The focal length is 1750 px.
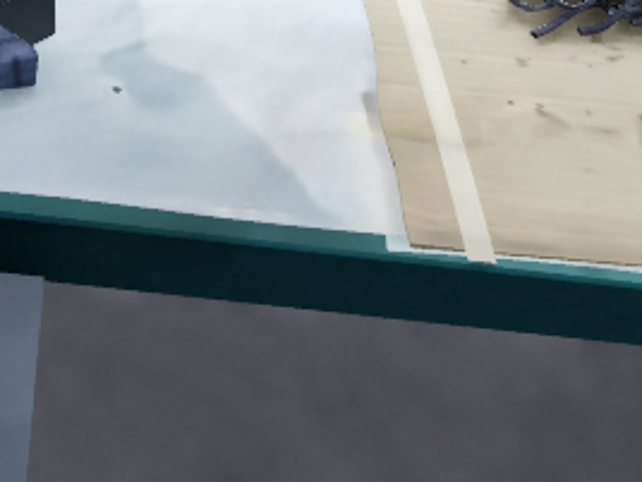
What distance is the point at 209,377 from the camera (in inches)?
63.21

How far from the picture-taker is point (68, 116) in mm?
661

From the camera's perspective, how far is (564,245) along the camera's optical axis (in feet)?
2.171

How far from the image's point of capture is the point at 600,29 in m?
0.766

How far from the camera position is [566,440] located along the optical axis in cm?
164.0

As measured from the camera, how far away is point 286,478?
153.7 cm

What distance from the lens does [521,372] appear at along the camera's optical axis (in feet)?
5.553

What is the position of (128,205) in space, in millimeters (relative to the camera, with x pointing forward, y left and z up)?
(632, 70, 13)

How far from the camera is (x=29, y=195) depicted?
0.626 m

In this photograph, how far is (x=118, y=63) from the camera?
692 mm
